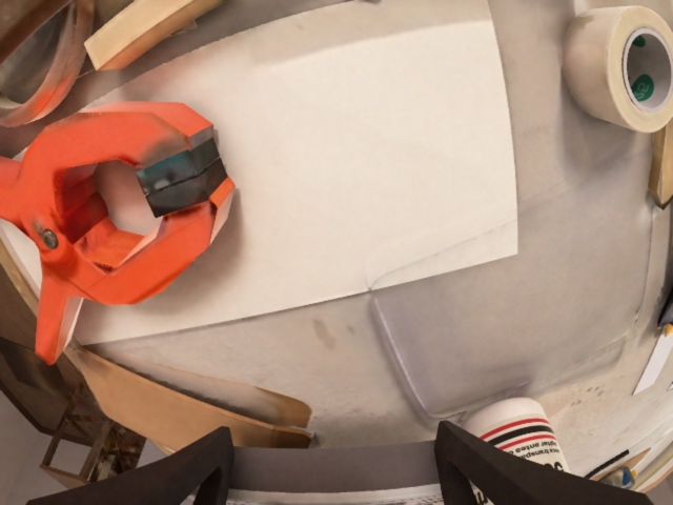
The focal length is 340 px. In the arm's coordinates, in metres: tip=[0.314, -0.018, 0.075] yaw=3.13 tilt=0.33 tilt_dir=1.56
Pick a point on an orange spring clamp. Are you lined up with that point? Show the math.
Orange spring clamp: pixel (98, 259)
Going straight down, the gripper lands at: (334, 342)
Offset right in the image ≈ -0.081 m
Offset up in the image ≈ 0.056 m
Image right, in the arm's axes = (cos(yaw), sin(yaw)) = (cos(3.13), sin(3.13)) = (-1.000, 0.012)
Image up, in the arm's axes = (-sin(yaw), cos(yaw)) = (-0.012, -1.000)
Move = offset right · image right + offset up · image up = -0.081 · (-1.000, 0.012) + 0.056 · (-0.012, -1.000) = (0.080, -0.057) m
Goal = tip + move = (0.314, -0.018) + (0.080, -0.057) = (0.394, -0.075) m
Length of the move = √(0.080² + (-0.057)²) = 0.098 m
Lined up (within 0.02 m)? 0.098 ≥ 0.02, so no
